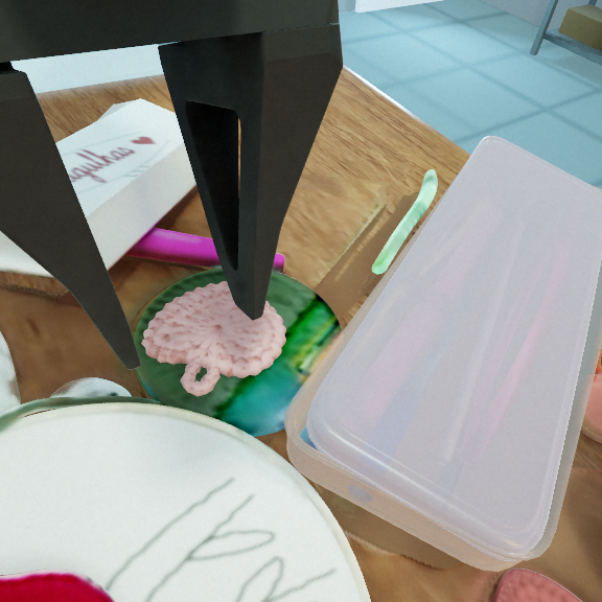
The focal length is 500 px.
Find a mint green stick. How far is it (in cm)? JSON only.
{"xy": [401, 234], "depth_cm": 22.1}
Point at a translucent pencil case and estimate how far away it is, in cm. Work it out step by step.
Position in the image: (490, 316)
Opposite edges: (374, 289), (587, 404)
Size in the image = sqrt((587 - 374)^2 + (404 - 289)^2) = 242 px
Real size ≈ 8.2 cm
Depth = focal length * real size / size in the image = 500 * 8.2 / 242 = 16.9 cm
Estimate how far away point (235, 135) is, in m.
0.146
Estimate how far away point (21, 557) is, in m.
0.127
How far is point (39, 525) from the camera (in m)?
0.133
